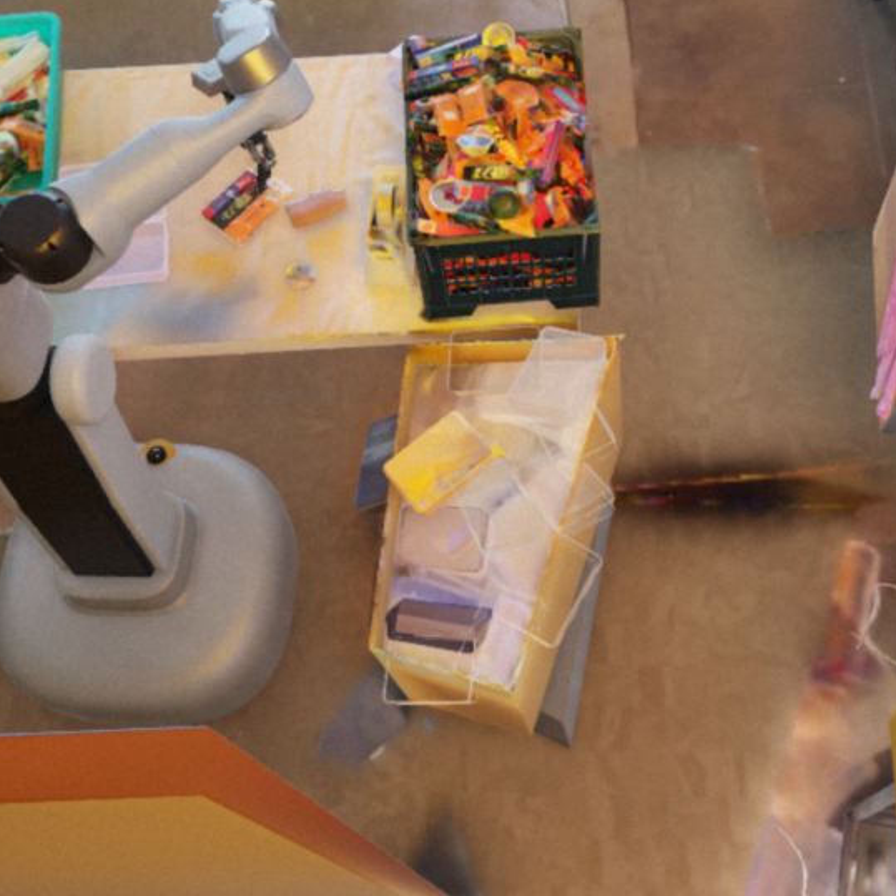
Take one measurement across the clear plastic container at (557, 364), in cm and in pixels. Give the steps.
Physical size ≈ 11.7 cm
Edge pixels: (526, 359), (590, 391)
Size in pixels = √((590 - 526)² + (391 - 359)²) = 72 px
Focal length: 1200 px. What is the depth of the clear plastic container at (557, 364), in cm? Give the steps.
Distance from the camera = focal length · physical size / size in pixels = 1200 · 11.7 / 72 = 195.0 cm
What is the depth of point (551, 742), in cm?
241.6
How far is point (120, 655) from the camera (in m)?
2.272
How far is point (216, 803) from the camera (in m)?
0.430
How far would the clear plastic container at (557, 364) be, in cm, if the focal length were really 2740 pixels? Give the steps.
Distance from the camera = focal length · physical size / size in pixels = 2740 · 11.7 / 72 = 445.2 cm
